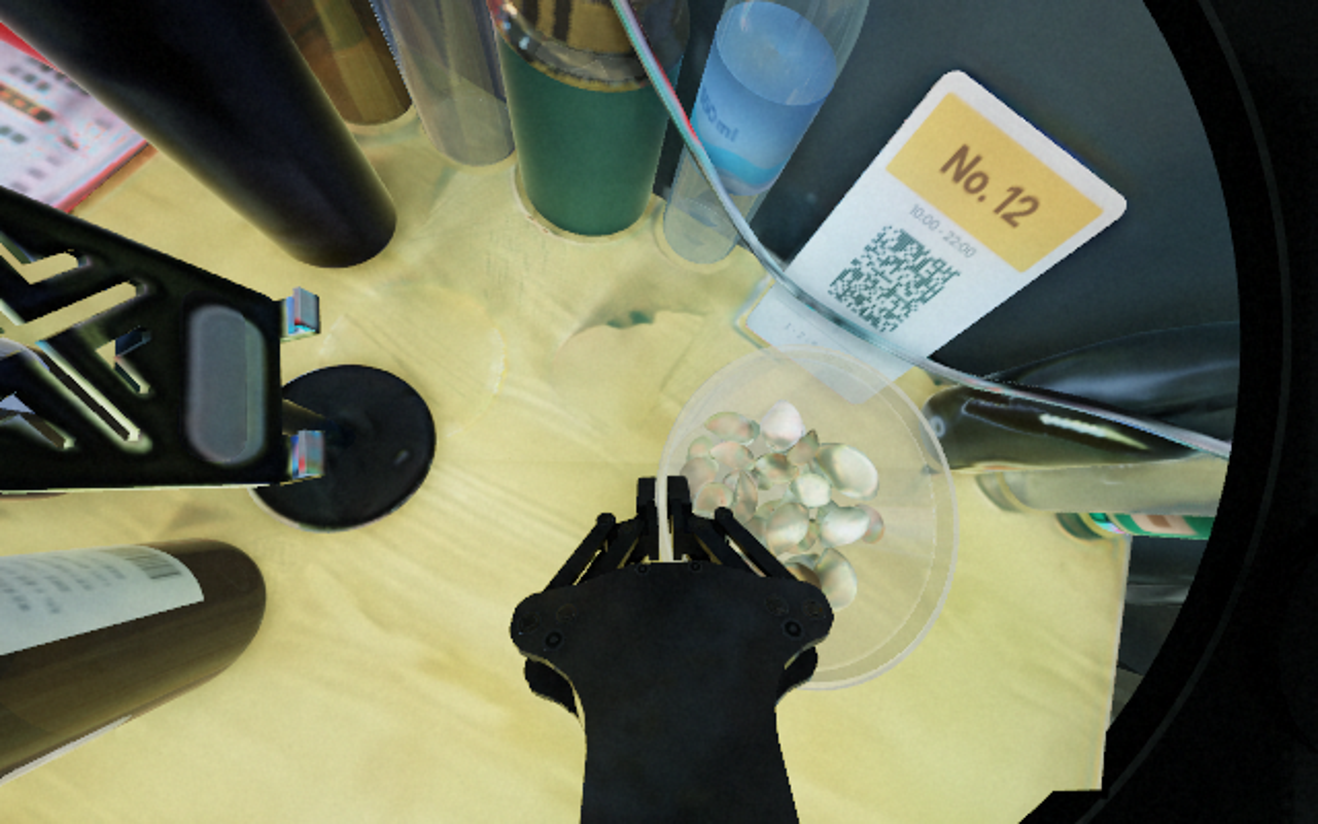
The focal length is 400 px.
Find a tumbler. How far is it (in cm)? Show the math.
Location: (264, 99)
Opposite edges: (166, 156), (279, 18)
Size in the image = √((279 − 166)² + (156 − 18)²) = 178 px
Actual size ≈ 7.7 cm
Distance = focal length × actual size / size in the image = 400 × 7.7 / 178 = 17.3 cm
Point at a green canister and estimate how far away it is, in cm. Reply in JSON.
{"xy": [602, 167], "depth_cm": 23.4}
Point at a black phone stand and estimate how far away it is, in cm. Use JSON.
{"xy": [326, 423], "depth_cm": 19.9}
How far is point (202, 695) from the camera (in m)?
0.203
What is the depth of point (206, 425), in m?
0.119
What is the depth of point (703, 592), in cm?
11.7
